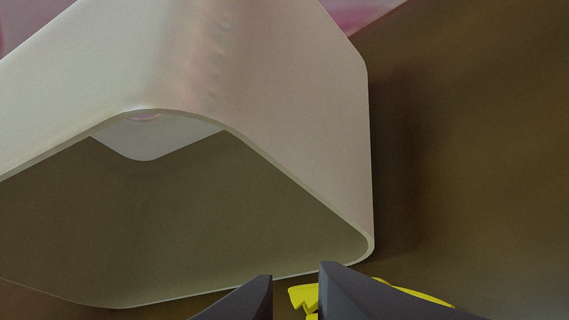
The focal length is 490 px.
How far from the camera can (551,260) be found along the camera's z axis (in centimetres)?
14.1

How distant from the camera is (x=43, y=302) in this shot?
30.4cm

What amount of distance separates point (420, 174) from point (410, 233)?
2.3cm

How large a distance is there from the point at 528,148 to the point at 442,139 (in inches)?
1.24

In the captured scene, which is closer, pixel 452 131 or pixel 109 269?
pixel 452 131

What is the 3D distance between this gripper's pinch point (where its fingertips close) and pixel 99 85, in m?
0.080

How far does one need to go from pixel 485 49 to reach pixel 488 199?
66 mm

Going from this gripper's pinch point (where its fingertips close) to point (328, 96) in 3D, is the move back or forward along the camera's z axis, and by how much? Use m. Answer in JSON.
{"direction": "forward", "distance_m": 0.075}

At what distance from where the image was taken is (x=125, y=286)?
254mm

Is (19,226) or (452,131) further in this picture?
(19,226)

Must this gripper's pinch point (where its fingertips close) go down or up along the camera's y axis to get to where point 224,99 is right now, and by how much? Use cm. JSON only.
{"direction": "up", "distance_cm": 4.0}

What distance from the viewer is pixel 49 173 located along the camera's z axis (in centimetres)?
25.3

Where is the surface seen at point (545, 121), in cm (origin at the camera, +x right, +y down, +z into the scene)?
(8.8, -1.3, 16.3)

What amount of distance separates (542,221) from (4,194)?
0.747 ft

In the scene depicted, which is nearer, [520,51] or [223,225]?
[520,51]

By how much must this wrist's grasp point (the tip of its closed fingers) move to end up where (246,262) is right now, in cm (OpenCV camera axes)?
(-1.8, 1.9, 12.5)

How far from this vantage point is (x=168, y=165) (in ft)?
0.933

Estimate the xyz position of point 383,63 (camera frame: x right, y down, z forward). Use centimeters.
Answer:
(4.6, -4.5, 22.4)

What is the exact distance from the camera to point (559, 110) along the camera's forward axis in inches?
6.37

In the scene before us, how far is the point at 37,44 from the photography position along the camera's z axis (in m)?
0.189

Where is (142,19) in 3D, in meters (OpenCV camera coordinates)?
(-0.039, -0.038, 0.132)

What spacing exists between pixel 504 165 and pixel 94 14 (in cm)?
14.7

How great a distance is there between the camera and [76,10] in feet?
0.586

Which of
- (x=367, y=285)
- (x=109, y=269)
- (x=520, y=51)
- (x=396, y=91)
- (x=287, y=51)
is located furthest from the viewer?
(x=109, y=269)

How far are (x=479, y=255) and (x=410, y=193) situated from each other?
36 mm

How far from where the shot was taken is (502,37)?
19.1 cm

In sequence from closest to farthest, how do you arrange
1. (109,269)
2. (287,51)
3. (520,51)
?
(287,51) → (520,51) → (109,269)
